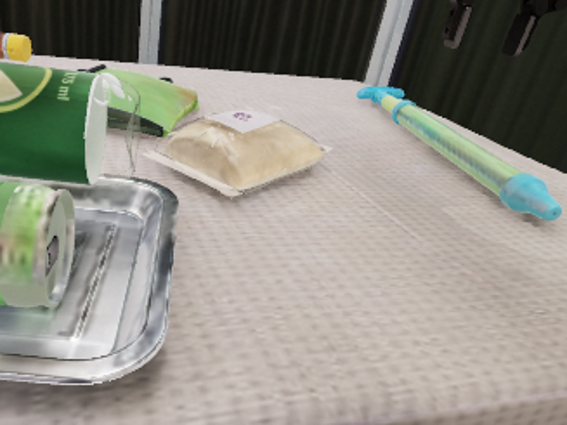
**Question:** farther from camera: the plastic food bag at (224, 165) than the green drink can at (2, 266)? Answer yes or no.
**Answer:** yes

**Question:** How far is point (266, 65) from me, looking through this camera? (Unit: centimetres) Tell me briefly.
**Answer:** From the lens, point (266, 65) is about 116.3 cm away.

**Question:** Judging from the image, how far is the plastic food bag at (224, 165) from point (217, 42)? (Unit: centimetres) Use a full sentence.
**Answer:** The distance of the plastic food bag at (224, 165) from point (217, 42) is about 86.0 cm.

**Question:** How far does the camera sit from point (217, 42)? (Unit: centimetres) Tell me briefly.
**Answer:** The depth at point (217, 42) is 112.4 cm.

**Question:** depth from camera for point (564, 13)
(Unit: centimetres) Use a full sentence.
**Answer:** The estimated depth of point (564, 13) from the camera is 118.0 cm.

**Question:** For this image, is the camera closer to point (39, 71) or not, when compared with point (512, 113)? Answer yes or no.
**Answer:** yes

